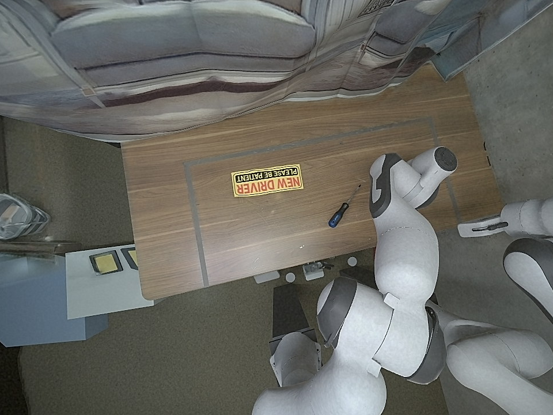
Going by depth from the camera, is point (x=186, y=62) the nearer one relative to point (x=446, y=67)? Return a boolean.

True

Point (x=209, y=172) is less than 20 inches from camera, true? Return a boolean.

False

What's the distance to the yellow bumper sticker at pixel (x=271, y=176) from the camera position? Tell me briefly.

Looks like 37 inches.

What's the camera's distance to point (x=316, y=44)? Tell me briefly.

Roughly 24 inches from the viewpoint.

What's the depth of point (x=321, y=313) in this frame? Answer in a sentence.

It's roughly 15 inches from the lens.

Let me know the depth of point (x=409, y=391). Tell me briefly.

65 inches.

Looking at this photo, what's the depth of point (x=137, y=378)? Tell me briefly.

Looks like 66 inches.

